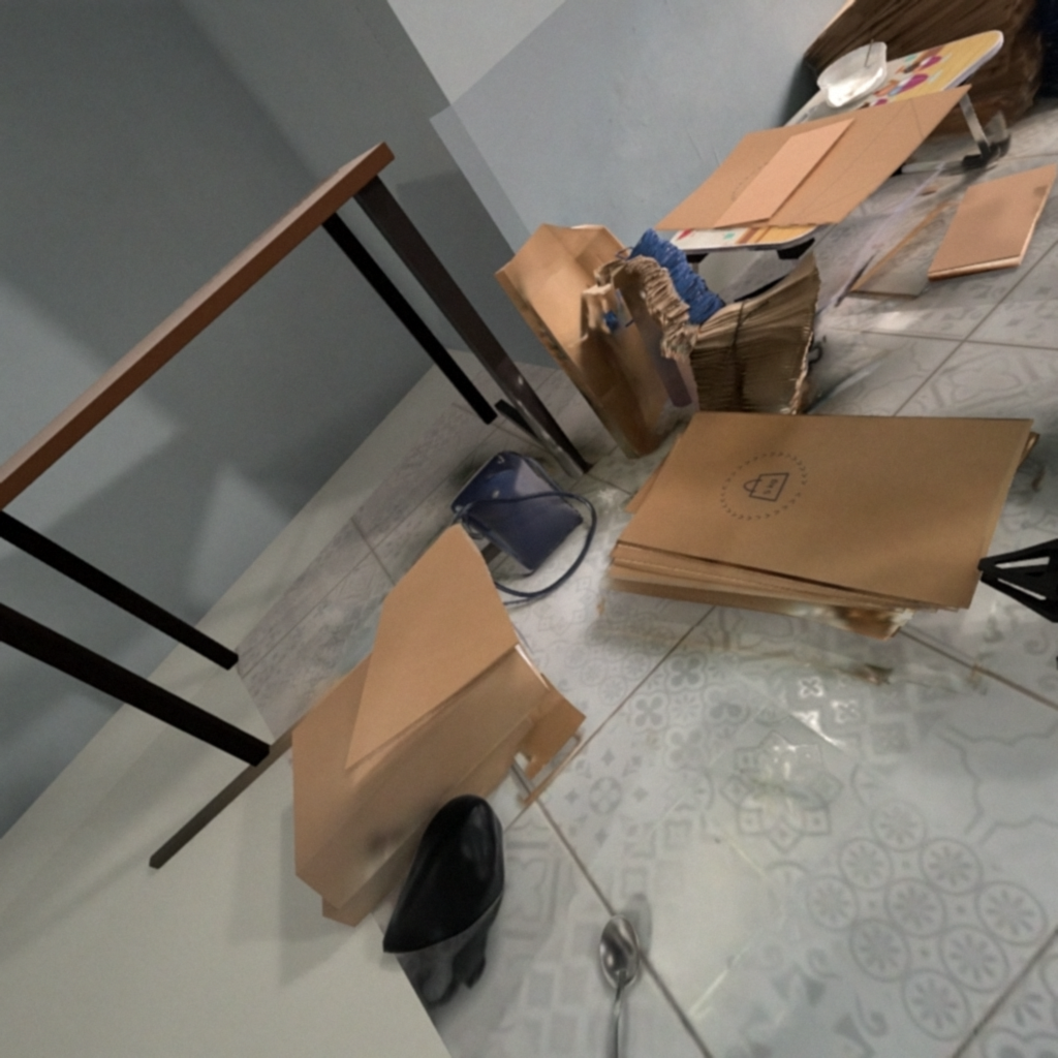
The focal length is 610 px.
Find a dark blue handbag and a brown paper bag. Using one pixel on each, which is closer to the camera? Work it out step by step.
Dark blue handbag: pixel (532, 533), depth ≈ 125.0 cm
Brown paper bag: pixel (841, 475), depth ≈ 87.0 cm
Compare the depths: 87.0 < 125.0
Answer: brown paper bag
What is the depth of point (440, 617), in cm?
102.9
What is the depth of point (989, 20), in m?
1.179
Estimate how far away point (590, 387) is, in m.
1.244
